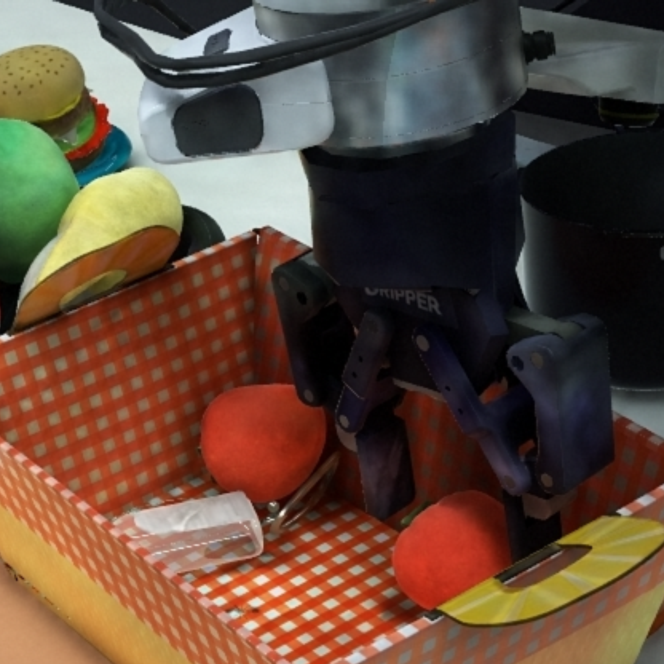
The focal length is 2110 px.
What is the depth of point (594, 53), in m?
0.72
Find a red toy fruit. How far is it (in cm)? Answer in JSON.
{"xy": [283, 434], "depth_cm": 86.2}
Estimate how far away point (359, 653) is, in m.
0.66
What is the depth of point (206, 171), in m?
1.21
